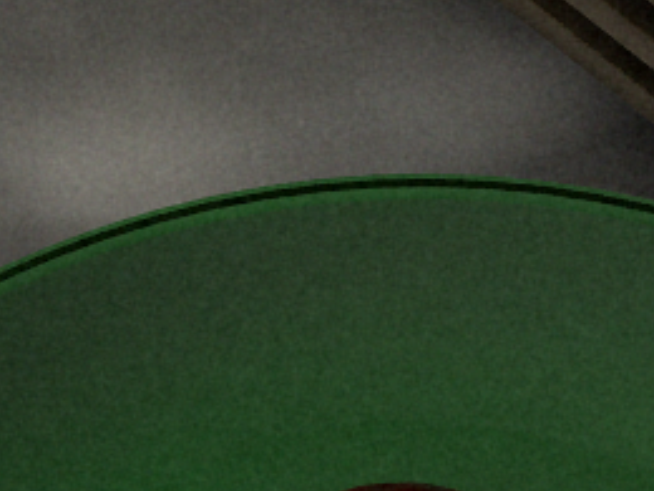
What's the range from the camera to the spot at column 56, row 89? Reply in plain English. About 0.205 meters.
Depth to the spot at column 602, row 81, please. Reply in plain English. Somewhere near 0.204 meters.
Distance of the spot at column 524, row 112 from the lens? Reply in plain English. Looks like 0.205 meters.
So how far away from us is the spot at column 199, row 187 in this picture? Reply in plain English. Its depth is about 0.204 meters.
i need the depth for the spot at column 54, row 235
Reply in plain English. Around 0.204 meters.
